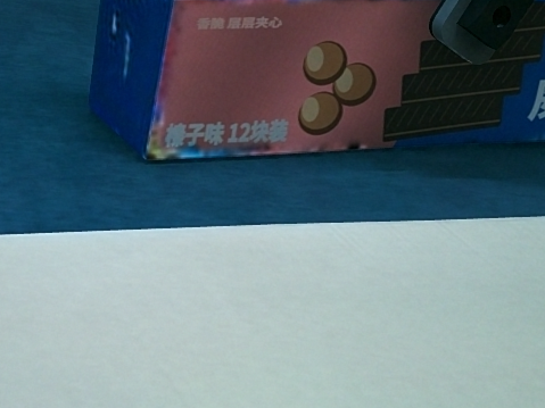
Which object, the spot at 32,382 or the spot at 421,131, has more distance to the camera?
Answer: That would be the spot at 421,131.
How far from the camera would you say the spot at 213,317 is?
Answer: About 0.470 metres.
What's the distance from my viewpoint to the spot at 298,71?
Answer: Roughly 0.597 metres from the viewpoint.
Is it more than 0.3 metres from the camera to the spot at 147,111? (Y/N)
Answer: Y
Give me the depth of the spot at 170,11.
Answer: Roughly 0.569 metres.
